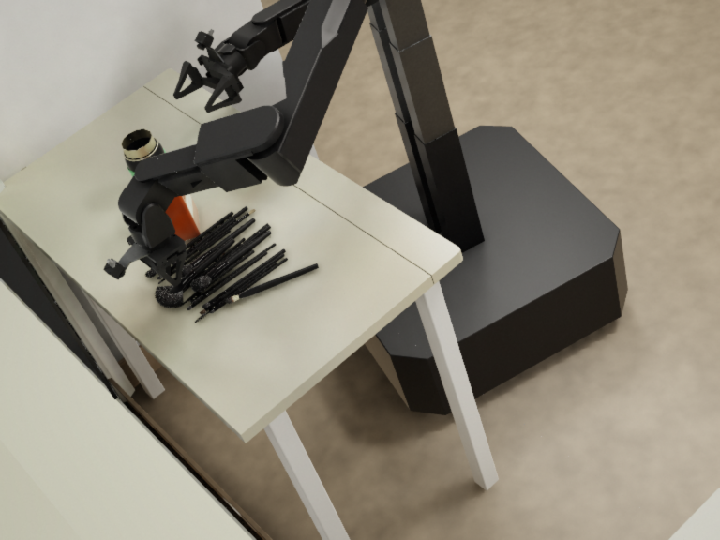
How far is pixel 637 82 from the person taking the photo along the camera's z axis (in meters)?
3.381

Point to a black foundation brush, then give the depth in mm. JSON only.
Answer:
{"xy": [287, 277], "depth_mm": 2105}

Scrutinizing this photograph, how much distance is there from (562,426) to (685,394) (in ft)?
0.934

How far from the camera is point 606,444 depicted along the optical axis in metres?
2.580

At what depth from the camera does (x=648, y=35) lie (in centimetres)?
351.8

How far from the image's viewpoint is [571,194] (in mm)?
2779

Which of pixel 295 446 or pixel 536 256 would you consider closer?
pixel 295 446

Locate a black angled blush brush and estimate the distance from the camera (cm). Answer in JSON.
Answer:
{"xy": [200, 260], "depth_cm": 219.0}

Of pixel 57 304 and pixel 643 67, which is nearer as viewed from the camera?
pixel 57 304

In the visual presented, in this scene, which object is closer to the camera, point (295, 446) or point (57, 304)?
point (295, 446)

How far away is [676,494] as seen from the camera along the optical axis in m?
2.455

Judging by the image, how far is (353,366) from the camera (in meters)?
2.920

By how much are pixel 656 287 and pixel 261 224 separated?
3.633ft

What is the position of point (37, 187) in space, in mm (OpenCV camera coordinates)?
(-691, -176, 2501)

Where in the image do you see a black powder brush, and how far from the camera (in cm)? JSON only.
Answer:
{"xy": [198, 283], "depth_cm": 213.8}

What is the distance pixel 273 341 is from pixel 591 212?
40.10 inches

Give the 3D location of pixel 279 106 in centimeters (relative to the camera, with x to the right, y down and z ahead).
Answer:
(-12.9, -26.4, 188.0)

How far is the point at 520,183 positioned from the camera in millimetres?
2849

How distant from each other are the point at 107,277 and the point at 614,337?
1.225 metres

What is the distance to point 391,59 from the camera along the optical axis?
8.012 feet
